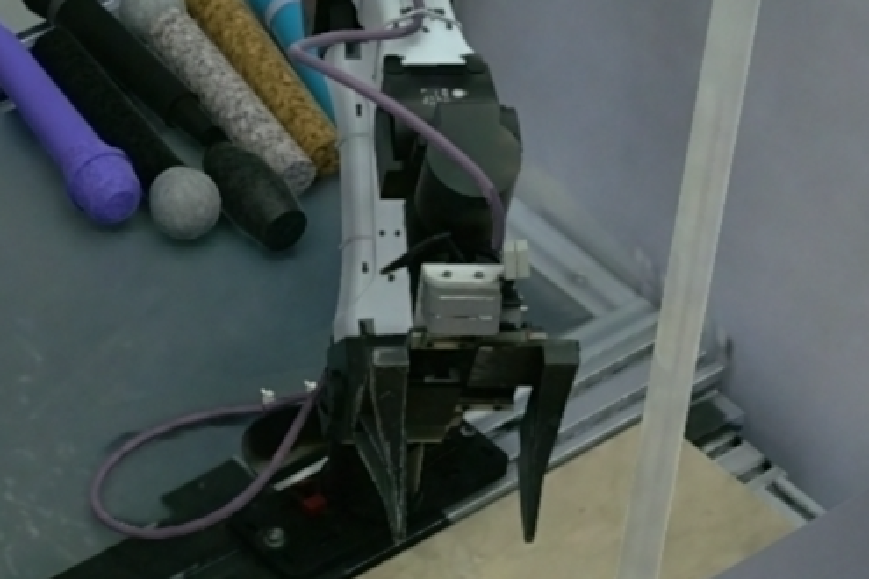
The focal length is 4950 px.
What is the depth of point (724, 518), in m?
3.332
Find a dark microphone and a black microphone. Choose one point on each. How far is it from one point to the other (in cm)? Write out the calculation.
Dark microphone: at (248, 188), depth ≈ 348.1 cm
Black microphone: at (93, 27), depth ≈ 362.6 cm
Offset in the image plane ≈ 16.5 cm
Depth offset = 362.6 − 348.1 = 14.5 cm
Straight-line distance = √(offset in the image plane² + depth offset²) = √(16.5² + 14.5²) = 22.0 cm
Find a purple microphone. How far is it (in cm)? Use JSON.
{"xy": [99, 176], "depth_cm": 347.7}
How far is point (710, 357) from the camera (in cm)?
345.7
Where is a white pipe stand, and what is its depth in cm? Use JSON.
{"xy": [646, 492], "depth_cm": 296.7}
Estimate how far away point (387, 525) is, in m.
3.285
